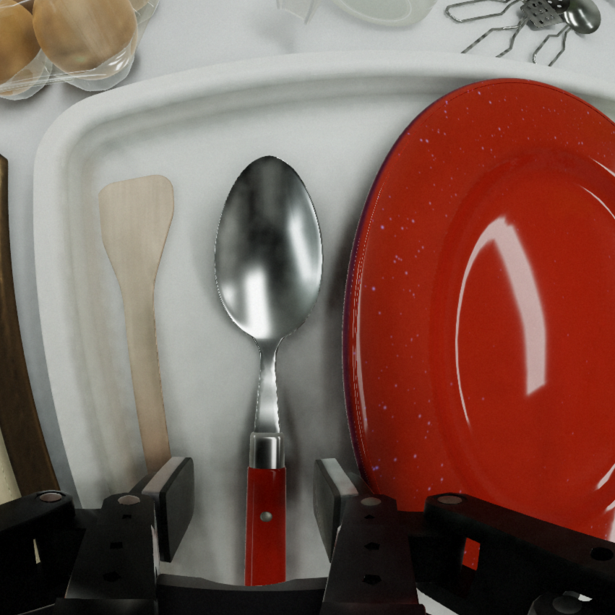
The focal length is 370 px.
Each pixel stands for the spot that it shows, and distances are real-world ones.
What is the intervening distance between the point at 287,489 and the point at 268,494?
12 millimetres

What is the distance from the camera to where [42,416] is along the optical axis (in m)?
0.13

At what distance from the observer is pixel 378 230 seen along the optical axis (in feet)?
0.40

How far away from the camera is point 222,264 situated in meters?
0.13

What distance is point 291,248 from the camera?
0.13m

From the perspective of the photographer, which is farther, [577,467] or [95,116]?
[577,467]

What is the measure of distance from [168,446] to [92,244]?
0.274ft

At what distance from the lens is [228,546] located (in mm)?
126

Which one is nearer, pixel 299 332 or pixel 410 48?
pixel 299 332

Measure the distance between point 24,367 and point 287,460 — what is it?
117 mm

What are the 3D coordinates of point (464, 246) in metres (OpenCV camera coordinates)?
(0.066, -0.026, 0.147)

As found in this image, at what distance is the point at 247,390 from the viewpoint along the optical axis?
134 millimetres

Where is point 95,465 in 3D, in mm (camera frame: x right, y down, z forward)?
(-67, 52, 99)

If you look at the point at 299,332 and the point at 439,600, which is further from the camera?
the point at 299,332

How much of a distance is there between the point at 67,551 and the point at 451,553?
8.6 cm

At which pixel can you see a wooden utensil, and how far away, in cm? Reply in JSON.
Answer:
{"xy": [146, 223], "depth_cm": 13.3}

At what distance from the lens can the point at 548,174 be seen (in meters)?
0.16

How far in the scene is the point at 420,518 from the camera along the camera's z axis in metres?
0.08
